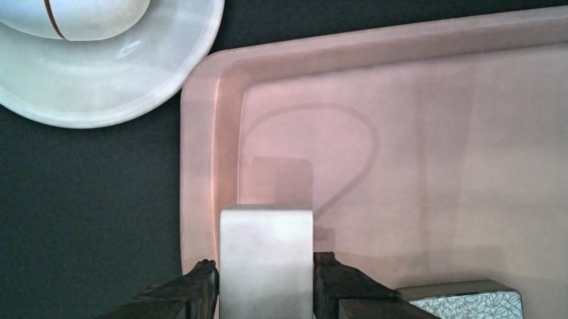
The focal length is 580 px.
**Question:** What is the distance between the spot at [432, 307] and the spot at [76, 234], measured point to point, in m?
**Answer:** Estimated: 0.125 metres.

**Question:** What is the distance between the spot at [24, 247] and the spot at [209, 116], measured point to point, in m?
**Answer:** Estimated: 0.082 metres.

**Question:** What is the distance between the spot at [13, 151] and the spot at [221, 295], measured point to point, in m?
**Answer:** Estimated: 0.120 metres.

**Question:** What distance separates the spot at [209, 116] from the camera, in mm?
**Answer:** The depth is 198 millimetres.

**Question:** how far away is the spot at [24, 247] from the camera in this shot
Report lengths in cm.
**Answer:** The camera is 20.8 centimetres from the spot at [24, 247].

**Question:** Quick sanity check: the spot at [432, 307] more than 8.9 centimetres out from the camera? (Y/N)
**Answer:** Y

